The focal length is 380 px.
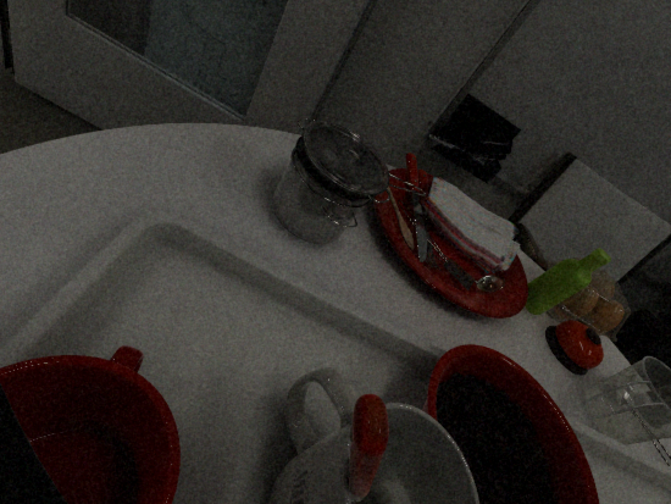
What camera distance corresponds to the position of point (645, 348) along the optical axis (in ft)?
4.402

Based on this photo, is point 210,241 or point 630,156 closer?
point 210,241

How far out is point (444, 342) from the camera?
1.349 ft

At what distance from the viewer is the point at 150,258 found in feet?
0.982

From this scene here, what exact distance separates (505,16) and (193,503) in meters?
1.223

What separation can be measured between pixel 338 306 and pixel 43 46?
1440mm

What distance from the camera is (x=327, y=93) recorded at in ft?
3.945

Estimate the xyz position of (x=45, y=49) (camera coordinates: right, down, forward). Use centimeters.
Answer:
(-91.3, -63.8, 119.9)

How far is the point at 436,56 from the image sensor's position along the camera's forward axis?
1100mm

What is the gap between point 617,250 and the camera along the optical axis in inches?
48.90

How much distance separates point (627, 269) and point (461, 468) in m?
1.382

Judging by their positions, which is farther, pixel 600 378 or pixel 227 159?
pixel 600 378

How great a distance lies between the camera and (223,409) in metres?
0.256

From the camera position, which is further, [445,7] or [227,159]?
[445,7]

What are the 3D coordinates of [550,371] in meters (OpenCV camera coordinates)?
(0.268, 0.149, 0.471)

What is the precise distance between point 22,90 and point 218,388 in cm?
156.2

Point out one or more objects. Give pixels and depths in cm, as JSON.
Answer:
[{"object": "red handled utensil", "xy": [362, 449], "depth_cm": 11.1}, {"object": "clear plastic cup", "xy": [626, 399], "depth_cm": 39.0}, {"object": "folded white cloth", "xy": [495, 250], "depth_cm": 53.2}, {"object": "red bowl", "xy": [493, 366], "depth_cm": 34.6}, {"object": "green bottle", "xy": [567, 283], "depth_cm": 48.8}]

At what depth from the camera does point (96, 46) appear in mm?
1156
